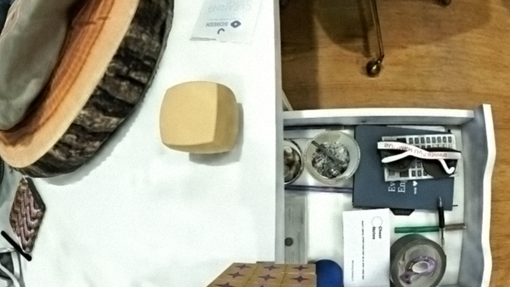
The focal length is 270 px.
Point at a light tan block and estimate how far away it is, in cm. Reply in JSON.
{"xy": [214, 121], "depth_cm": 18.7}
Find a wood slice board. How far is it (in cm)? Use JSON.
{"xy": [117, 28], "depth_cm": 20.3}
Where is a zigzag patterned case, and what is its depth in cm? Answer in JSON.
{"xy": [28, 201], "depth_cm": 30.7}
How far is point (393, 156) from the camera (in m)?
0.371
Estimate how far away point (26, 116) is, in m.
0.240
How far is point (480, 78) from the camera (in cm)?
78.0
